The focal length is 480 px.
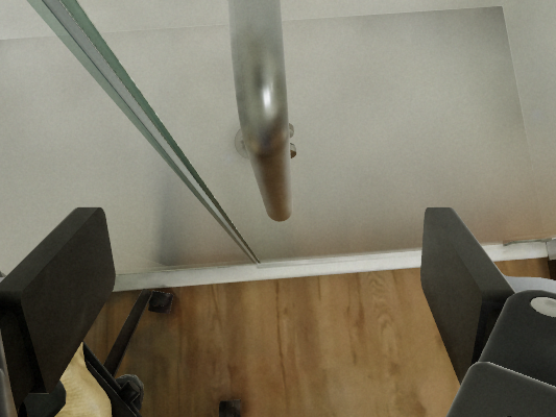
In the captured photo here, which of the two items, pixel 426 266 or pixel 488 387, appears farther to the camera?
pixel 426 266

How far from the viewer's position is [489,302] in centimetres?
7.7

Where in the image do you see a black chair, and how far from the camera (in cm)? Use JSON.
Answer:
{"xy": [129, 399], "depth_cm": 76.9}

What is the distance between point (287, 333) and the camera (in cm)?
125.5

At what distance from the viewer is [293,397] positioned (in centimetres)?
122.3

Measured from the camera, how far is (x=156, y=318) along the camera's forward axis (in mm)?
1273

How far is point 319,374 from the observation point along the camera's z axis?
123.2 cm

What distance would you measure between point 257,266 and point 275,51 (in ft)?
3.748

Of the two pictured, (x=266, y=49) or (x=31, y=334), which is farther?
(x=266, y=49)

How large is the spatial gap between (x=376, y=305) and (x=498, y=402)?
4.131ft

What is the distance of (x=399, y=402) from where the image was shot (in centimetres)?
121.2

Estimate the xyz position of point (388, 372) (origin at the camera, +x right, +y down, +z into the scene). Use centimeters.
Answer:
(28.3, 42.0, 122.8)

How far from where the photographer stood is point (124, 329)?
113.5 cm

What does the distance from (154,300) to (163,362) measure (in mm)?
172

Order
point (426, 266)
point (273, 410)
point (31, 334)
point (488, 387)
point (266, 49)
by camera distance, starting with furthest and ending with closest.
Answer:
1. point (273, 410)
2. point (266, 49)
3. point (426, 266)
4. point (31, 334)
5. point (488, 387)

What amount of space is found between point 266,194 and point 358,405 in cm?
110.2

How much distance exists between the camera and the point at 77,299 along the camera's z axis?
3.96 inches

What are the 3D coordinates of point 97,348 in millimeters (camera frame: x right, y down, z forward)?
(-462, 360, 1262)
